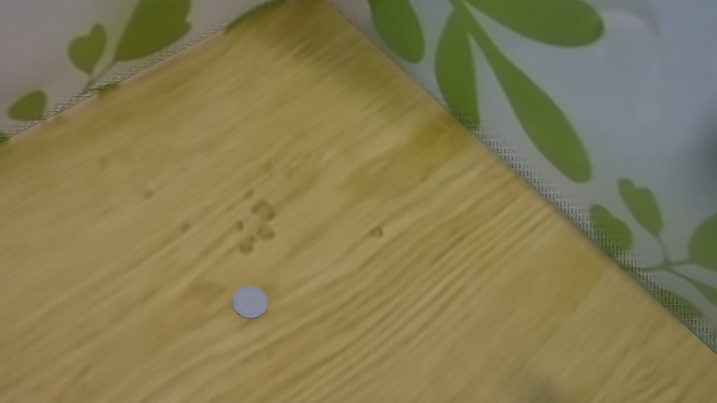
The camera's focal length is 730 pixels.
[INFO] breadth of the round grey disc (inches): 0.8
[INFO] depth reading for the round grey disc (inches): 16.1
